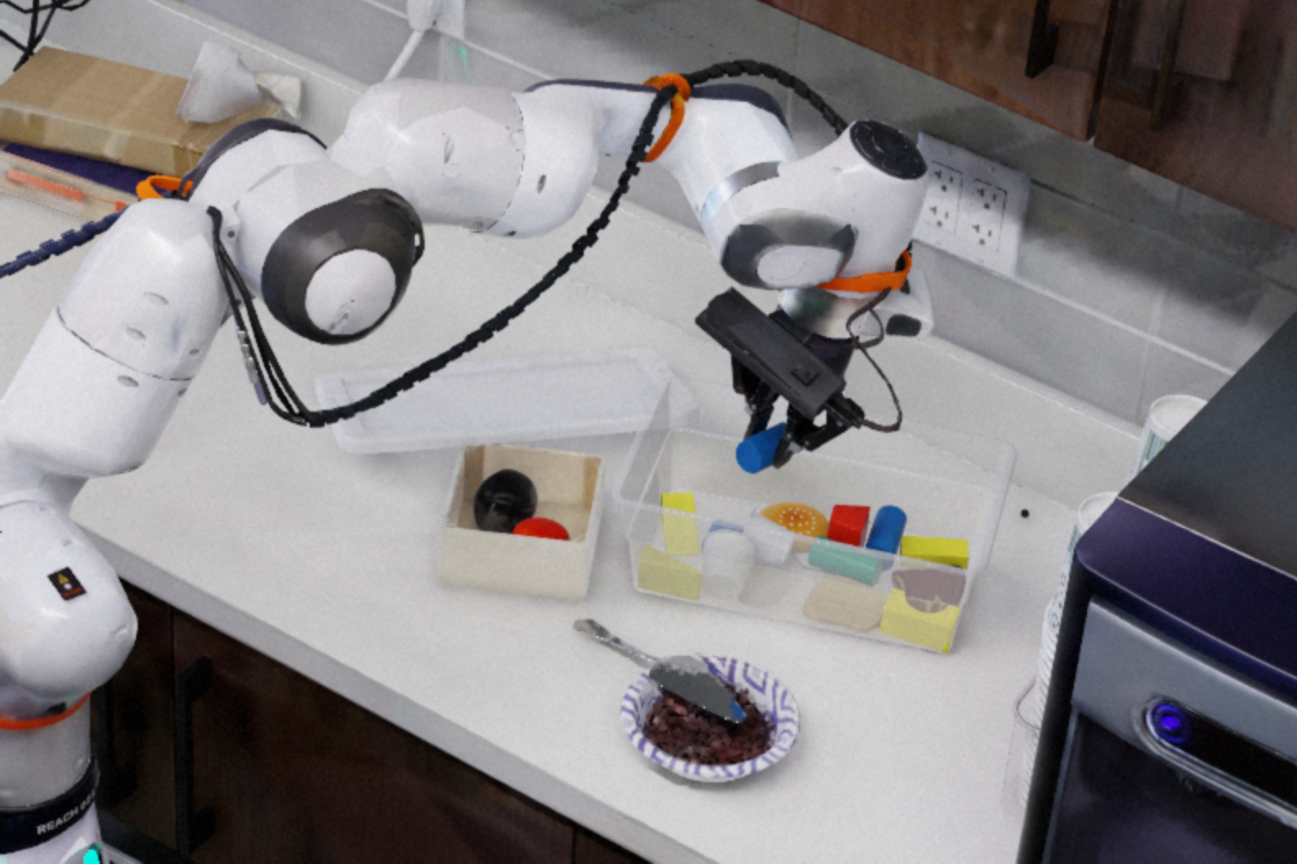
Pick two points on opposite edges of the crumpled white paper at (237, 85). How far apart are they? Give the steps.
Real size ≈ 6.6 cm
Edge pixels: (237, 49), (237, 114)
Apparent size = 114 − 49 = 65 px
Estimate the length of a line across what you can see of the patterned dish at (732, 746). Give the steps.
Real size ≈ 15.0 cm
Edge pixels: (619, 717), (799, 717)
Apparent size = 799 − 619 = 180 px
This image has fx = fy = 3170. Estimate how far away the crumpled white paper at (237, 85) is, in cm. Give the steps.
Distance from the camera = focal length × real size / apparent size = 3170 × 6.6 / 65 = 321.9 cm
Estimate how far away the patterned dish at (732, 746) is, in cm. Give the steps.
Distance from the camera = focal length × real size / apparent size = 3170 × 15.0 / 180 = 264.2 cm
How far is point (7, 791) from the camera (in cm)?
238.4
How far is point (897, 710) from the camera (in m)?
2.728
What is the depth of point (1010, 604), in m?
2.861
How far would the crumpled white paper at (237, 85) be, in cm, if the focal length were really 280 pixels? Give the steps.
Distance from the camera = focal length × real size / apparent size = 280 × 6.6 / 65 = 28.4 cm
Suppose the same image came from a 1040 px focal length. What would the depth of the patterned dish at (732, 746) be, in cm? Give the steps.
Distance from the camera = focal length × real size / apparent size = 1040 × 15.0 / 180 = 86.7 cm
